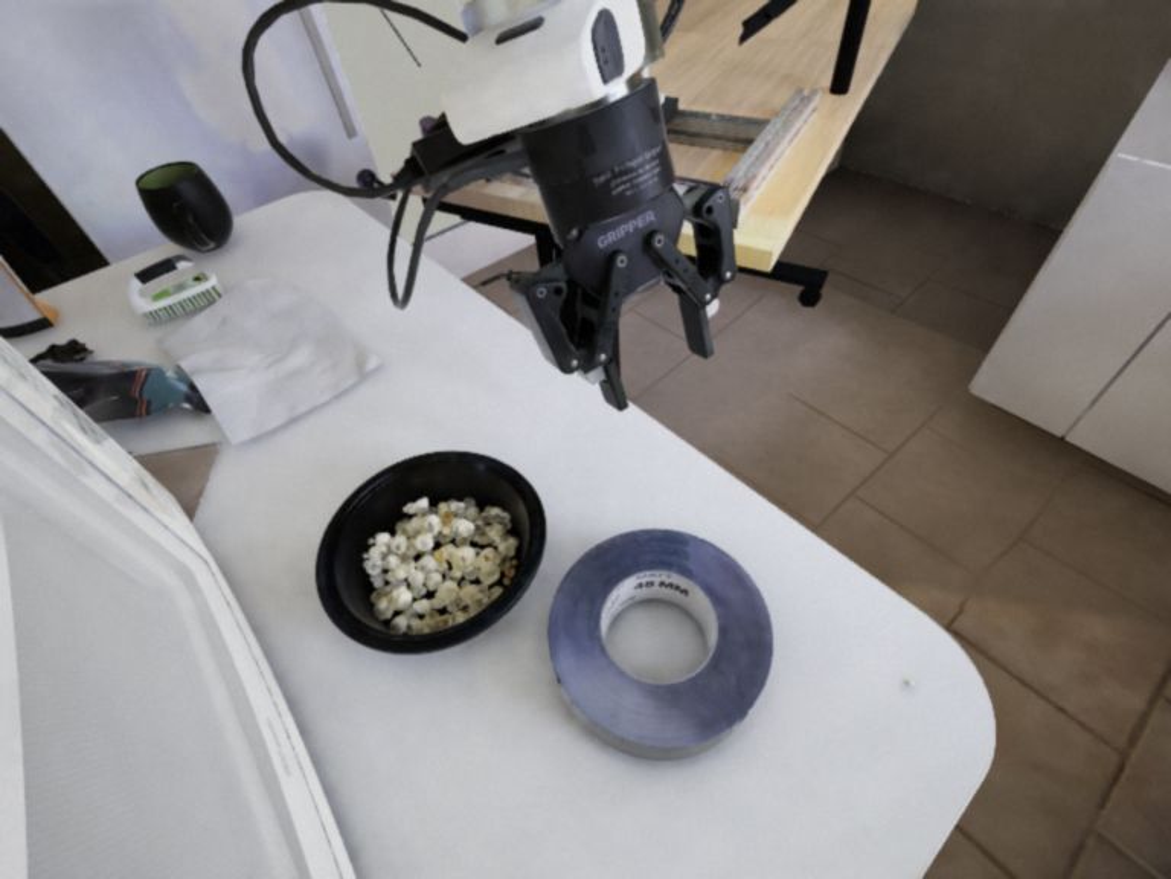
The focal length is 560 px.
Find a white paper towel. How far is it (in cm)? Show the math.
Location: (305, 356)
Opposite edges: (203, 396), (326, 312)
Apparent size = sqrt((326 - 203)**2 + (396 - 312)**2) = 149 px
True size ~ 18.3 cm
Distance = focal length * true size / apparent size = 560 * 18.3 / 149 = 68.8 cm
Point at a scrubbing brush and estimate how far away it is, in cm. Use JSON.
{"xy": [174, 301], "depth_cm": 75.8}
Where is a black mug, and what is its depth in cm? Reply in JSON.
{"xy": [177, 217], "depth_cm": 81.5}
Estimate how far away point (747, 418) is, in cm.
156.8
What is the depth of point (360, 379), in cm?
65.8
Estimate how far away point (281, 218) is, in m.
0.941
